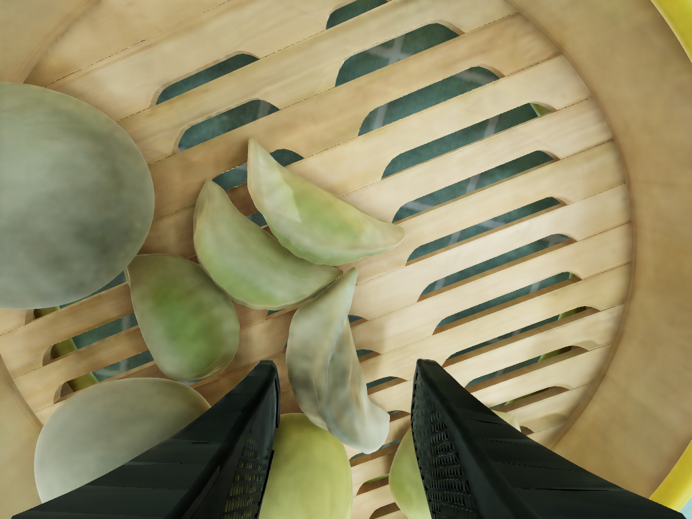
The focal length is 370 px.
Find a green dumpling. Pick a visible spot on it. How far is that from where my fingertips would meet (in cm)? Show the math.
Where the fingertips would meet: at (343, 387), depth ~ 11.3 cm
Green dumpling: at (194, 336), depth ~ 10.9 cm
Forward = object depth - fingertip depth = 10.9 - 11.3 = -0.4 cm
Right of the fingertips ~ -4.3 cm
Down from the fingertips ~ -1.6 cm
Straight-line distance = sqrt(forward**2 + right**2 + down**2) = sqrt((-0.4)**2 + (-4.3)**2 + (-1.6)**2) = 4.6 cm
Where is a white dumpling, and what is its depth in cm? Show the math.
Location: (330, 401)
Opposite edges: (316, 296), (350, 447)
Span in the image = sqrt((350 - 316)**2 + (447 - 296)**2) = 155 px
True span ~ 4.3 cm
Depth = focal length * true span / span in the image = 370 * 4.3 / 155 = 10.3 cm
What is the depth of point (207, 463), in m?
0.061
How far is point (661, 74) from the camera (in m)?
0.085
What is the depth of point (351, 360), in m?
0.110
